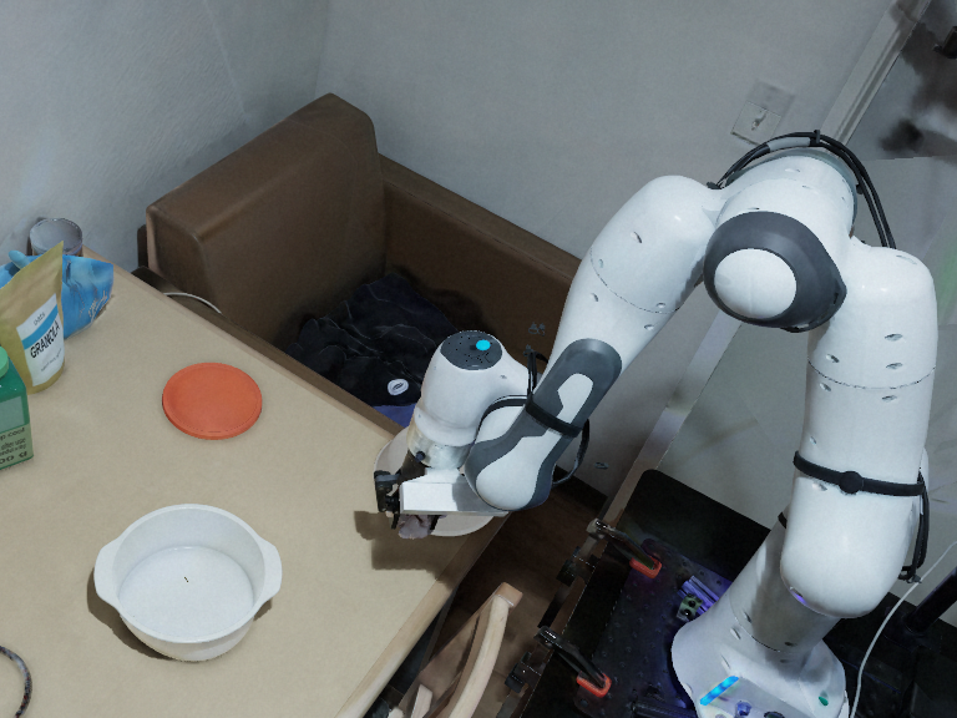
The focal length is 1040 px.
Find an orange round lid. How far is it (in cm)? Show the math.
Pixel: (209, 416)
Endpoints: (162, 401), (261, 401)
Apparent size = 261 − 162 = 99 px
Physical size ≈ 15.6 cm
Depth = focal length × physical size ÷ apparent size = 1040 × 15.6 ÷ 99 = 163.9 cm
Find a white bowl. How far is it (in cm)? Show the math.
Pixel: (211, 560)
Endpoints: (127, 527), (249, 627)
Apparent size = √((249 − 127)² + (627 − 527)²) = 158 px
Physical size ≈ 20.8 cm
Depth = focal length × physical size ÷ apparent size = 1040 × 20.8 ÷ 158 = 136.9 cm
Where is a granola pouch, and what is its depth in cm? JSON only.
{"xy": [20, 323], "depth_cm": 151.1}
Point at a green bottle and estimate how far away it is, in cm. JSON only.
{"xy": [0, 431], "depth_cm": 145.0}
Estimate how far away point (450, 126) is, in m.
2.239
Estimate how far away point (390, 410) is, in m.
1.957
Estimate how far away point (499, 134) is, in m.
2.179
